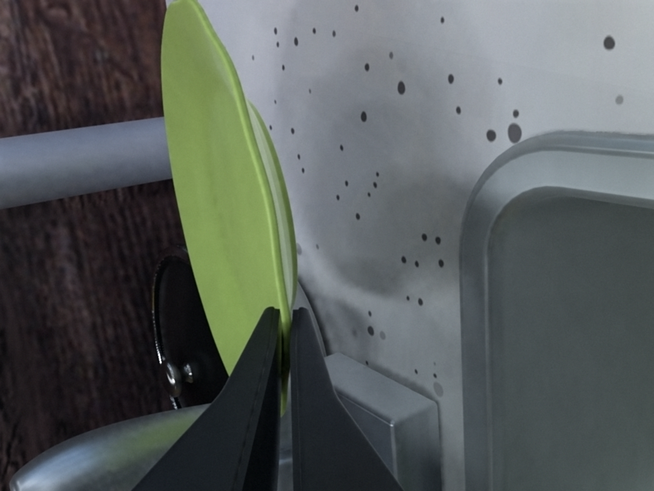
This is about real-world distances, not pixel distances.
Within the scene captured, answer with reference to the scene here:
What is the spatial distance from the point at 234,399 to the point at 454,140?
0.10 meters

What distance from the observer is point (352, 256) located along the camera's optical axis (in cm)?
23.3

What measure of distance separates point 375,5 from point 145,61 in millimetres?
150

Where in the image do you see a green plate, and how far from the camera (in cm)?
(232,285), 19.5 cm

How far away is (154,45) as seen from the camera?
314mm

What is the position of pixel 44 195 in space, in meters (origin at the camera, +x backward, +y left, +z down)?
(-0.270, 0.106, -0.019)

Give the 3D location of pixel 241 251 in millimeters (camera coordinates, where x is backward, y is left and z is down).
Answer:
(-181, 22, 2)

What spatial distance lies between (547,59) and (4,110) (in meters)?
0.22

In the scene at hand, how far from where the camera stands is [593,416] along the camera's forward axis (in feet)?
0.67

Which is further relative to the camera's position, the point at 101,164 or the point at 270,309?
the point at 101,164

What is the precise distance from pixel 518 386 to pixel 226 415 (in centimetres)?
10.5

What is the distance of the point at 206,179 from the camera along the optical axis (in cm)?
19.7

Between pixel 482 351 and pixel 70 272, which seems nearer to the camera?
pixel 482 351

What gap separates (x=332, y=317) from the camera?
0.25 meters

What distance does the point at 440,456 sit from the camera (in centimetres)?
21.6

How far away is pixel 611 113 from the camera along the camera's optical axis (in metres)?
0.14

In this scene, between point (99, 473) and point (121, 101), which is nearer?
point (99, 473)

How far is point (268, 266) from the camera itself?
158 mm
